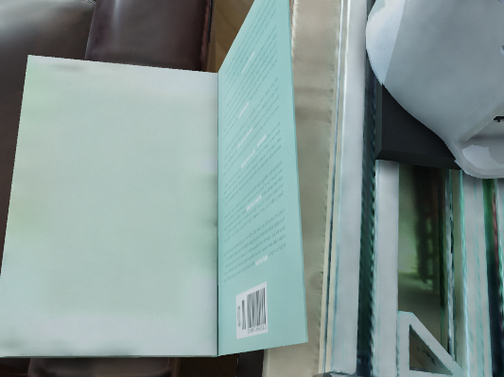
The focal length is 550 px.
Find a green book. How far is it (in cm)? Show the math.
Position in the image: (131, 179)
Endpoints: (133, 65), (150, 356)
Apparent size = sqrt((150 - 133)^2 + (356 - 65)^2) = 291 px
True size ≈ 23.5 cm
Distance from the camera = focal length * true size / apparent size = 550 * 23.5 / 291 = 44.4 cm
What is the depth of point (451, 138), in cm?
33.4
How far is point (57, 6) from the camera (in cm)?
73.7
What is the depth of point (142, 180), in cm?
43.5
